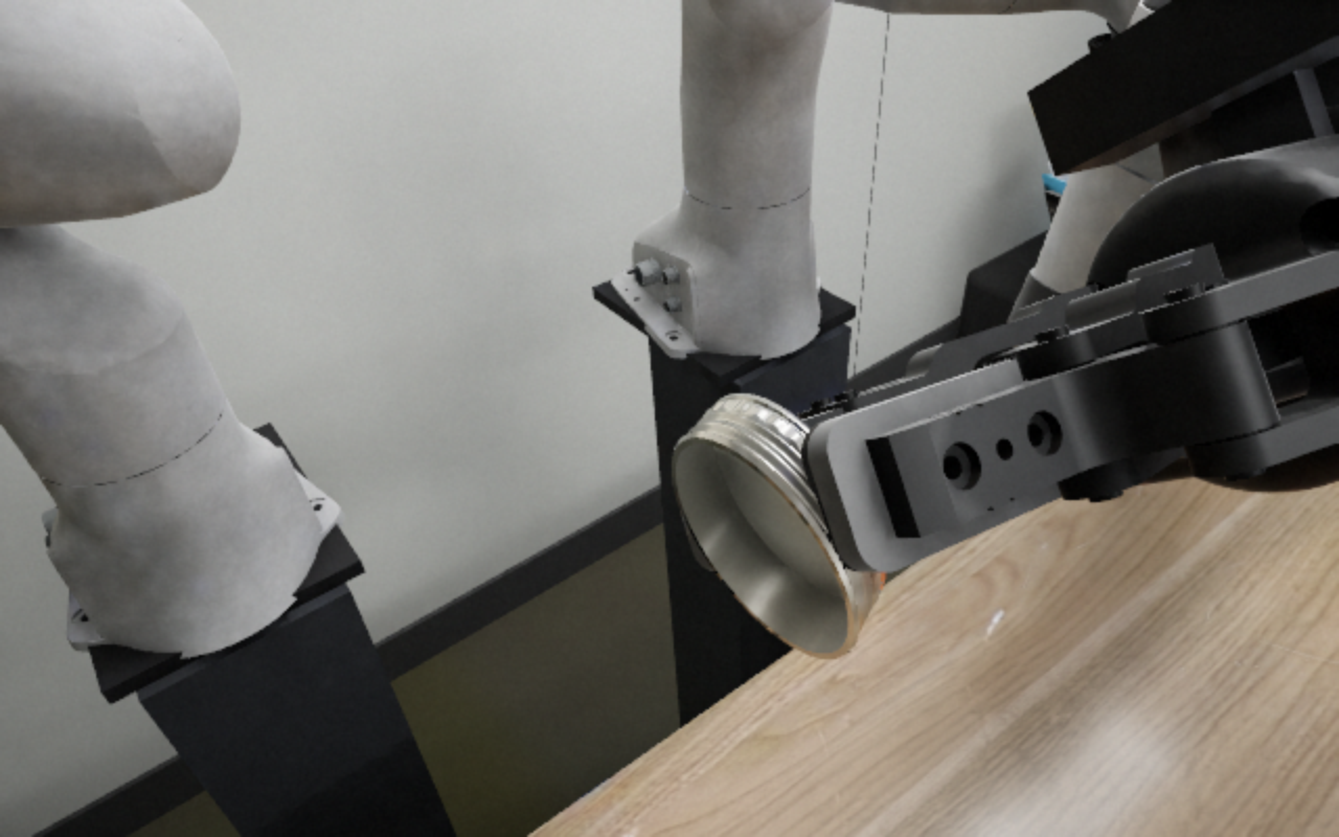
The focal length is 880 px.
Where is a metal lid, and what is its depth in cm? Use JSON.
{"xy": [758, 480], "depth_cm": 15.0}
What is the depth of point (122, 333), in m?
0.469
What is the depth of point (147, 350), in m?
0.479
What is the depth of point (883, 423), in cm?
12.2
